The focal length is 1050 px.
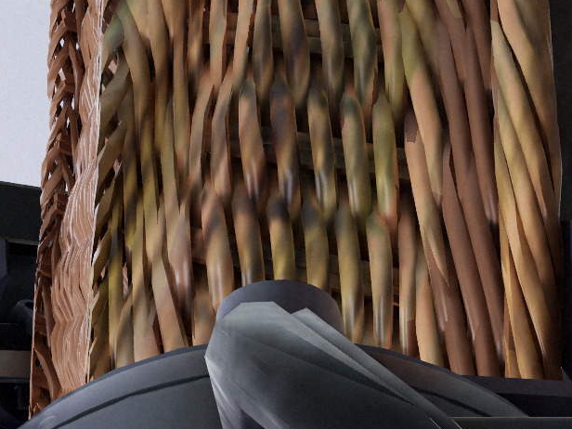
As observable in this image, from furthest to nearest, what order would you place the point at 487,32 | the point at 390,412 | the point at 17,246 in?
the point at 17,246 > the point at 487,32 > the point at 390,412

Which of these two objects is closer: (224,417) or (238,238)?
(224,417)

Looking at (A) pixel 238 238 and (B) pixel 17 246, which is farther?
(B) pixel 17 246

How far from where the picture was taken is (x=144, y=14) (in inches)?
6.83

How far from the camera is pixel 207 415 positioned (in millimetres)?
61

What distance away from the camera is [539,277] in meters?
0.153

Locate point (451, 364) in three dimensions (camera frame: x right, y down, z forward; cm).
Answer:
(2.5, 2.3, 16.1)

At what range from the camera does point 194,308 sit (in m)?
0.166

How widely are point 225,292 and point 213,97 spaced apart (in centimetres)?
3.2

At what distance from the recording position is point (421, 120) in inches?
6.48

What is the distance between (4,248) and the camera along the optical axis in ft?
0.934

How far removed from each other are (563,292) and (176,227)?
0.060 m

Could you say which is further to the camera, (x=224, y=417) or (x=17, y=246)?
(x=17, y=246)

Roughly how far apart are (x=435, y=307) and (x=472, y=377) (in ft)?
0.251

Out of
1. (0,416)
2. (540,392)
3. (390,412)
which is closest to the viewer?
(390,412)

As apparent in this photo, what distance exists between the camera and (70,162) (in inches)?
12.12

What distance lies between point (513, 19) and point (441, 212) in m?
0.031

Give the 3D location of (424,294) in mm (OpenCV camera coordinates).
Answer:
(21, 12, 162)

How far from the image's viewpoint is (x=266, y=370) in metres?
0.041

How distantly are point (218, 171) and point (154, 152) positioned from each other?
0.041 ft

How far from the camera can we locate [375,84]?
167mm

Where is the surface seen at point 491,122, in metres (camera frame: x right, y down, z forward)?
(0.032, -0.014, 0.165)
